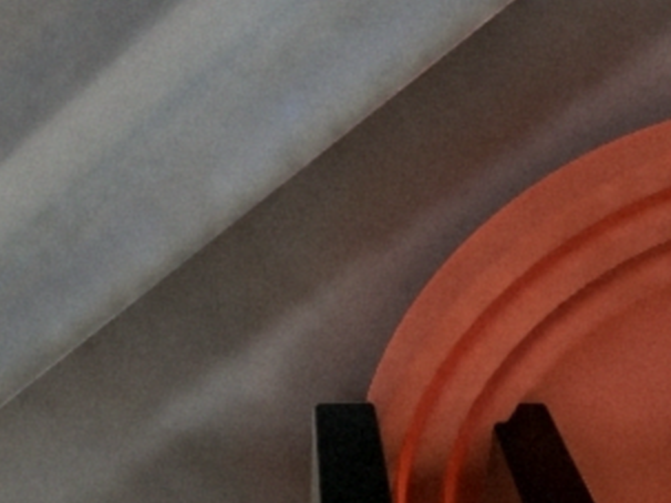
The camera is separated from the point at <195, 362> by 11.2 centimetres.
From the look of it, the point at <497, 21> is 9.6 centimetres from the camera.
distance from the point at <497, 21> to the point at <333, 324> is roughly 4.3 centimetres
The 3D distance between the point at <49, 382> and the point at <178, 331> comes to 2.0 centimetres.
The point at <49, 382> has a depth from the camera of 11.2 centimetres.
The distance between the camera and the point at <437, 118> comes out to 10.0 centimetres.
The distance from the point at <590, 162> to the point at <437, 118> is 1.9 centimetres.
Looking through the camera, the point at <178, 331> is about 11.0 centimetres away.
